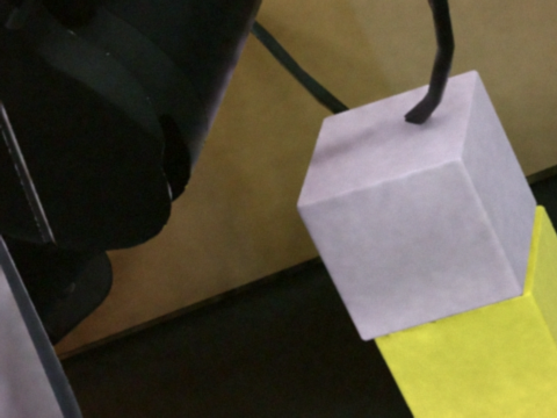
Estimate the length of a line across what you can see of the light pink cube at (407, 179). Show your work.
Physical span: about 4.8 cm
Opposite edges: (382, 100), (451, 315)
Apparent span = sqrt((451 - 382)^2 + (315 - 100)^2) = 226 px
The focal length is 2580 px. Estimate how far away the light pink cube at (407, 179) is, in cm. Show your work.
Depth = focal length * physical span / apparent span = 2580 * 4.8 / 226 = 54.8 cm
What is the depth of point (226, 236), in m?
0.622
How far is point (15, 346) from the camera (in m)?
0.107
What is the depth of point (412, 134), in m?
0.513
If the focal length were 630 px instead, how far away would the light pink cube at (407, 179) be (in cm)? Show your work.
Depth = focal length * physical span / apparent span = 630 * 4.8 / 226 = 13.4 cm
